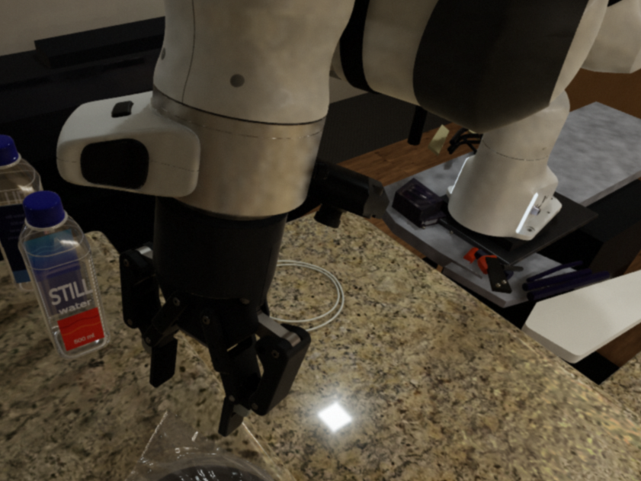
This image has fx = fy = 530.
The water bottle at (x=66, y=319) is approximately 5.9 cm in width.
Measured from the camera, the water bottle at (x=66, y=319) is 51.5 cm away.
